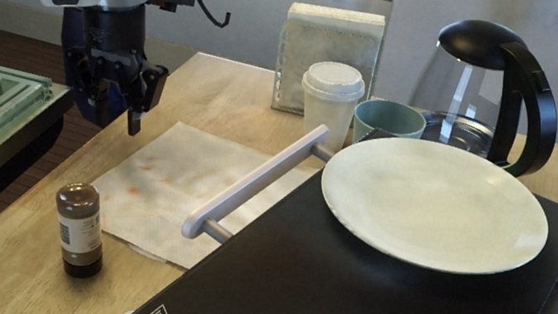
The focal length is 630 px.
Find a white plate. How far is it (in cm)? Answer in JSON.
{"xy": [392, 207], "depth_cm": 50.2}
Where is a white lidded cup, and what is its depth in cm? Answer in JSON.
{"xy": [330, 81], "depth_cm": 88.8}
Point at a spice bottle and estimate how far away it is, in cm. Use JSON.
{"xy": [77, 218], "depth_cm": 65.7}
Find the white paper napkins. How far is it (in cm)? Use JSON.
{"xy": [313, 16], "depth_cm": 94.8}
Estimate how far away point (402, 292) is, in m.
0.433
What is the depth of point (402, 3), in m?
1.753
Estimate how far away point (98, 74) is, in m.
0.805
